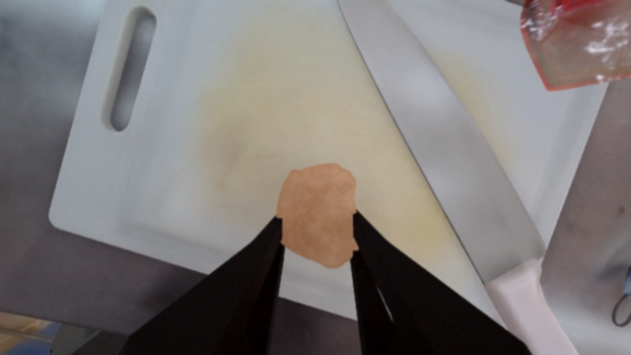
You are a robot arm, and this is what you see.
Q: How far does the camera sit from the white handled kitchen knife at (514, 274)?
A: The camera is 5.8 inches from the white handled kitchen knife at (514, 274).
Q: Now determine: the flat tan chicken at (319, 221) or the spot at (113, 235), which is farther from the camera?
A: The spot at (113, 235), it's more distant.
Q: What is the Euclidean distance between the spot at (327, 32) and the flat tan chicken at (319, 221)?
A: About 5.1 inches.
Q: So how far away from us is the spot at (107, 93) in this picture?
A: Approximately 6.0 inches.
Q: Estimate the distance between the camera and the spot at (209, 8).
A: Roughly 5.8 inches.
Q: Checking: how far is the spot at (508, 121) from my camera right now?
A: The depth is 6.0 inches.
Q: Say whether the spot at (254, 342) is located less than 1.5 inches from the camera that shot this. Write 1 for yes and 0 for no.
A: 0
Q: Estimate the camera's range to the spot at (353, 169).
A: That's 6.0 inches.
